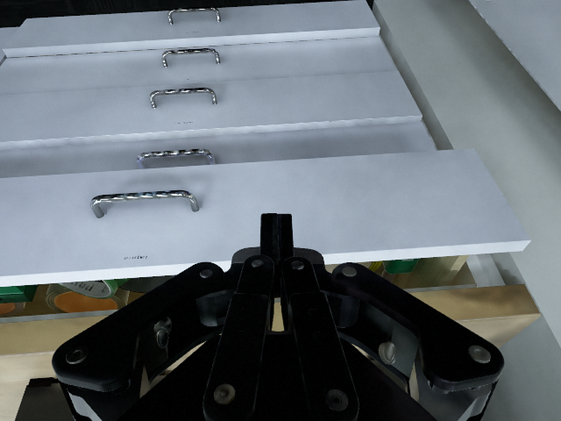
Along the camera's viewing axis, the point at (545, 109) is sixty-one centimetres out.
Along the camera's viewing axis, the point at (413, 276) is fifty-seven centimetres out.
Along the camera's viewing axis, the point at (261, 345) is ten centimetres out.
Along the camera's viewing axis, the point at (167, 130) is fifty-eight centimetres out.
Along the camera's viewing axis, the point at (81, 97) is sixty-five centimetres out.
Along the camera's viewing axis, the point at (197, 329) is fourteen centimetres out.
